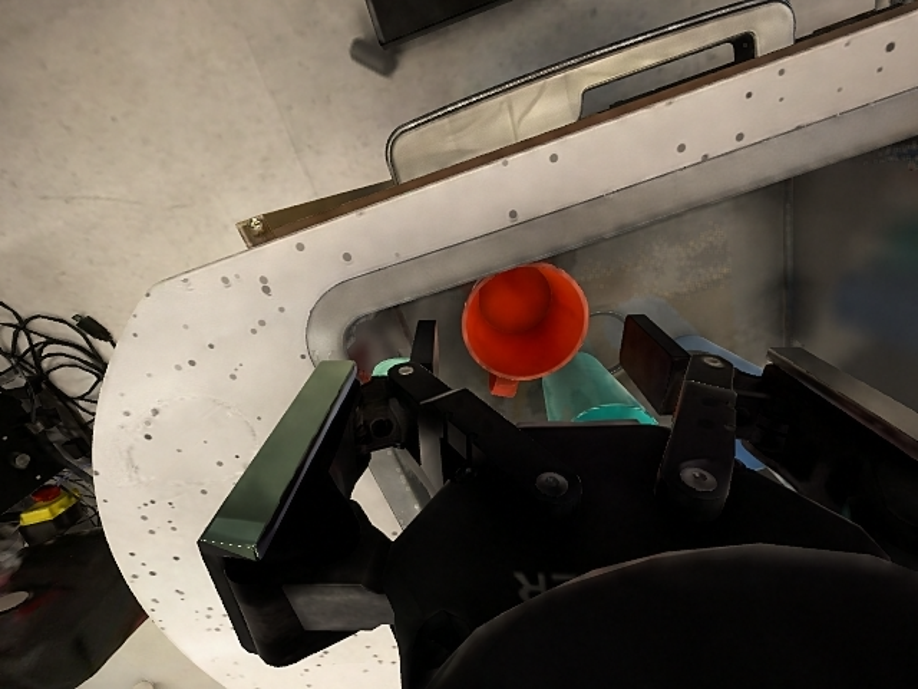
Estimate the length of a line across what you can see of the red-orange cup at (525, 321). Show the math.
Physical size ≈ 5.8 cm
Endpoints: (469, 351), (583, 291)
Apparent size = √((583 - 469)² + (351 - 291)²) = 129 px
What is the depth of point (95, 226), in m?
0.689
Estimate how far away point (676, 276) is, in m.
0.222
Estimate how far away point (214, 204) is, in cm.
67.6
